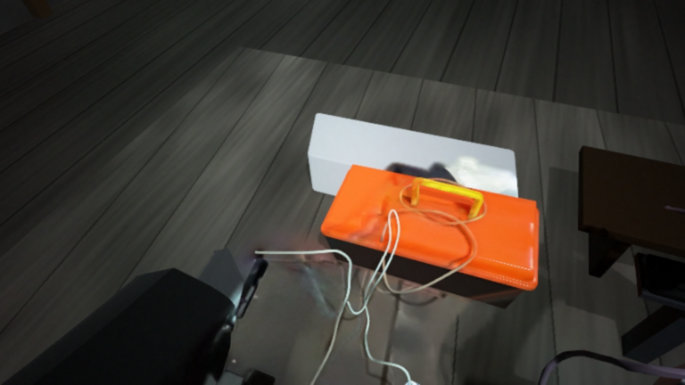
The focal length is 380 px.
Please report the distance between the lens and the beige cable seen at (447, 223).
about 77.1 centimeters
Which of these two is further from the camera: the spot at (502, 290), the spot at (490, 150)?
the spot at (490, 150)
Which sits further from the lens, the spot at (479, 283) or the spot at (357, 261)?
the spot at (357, 261)
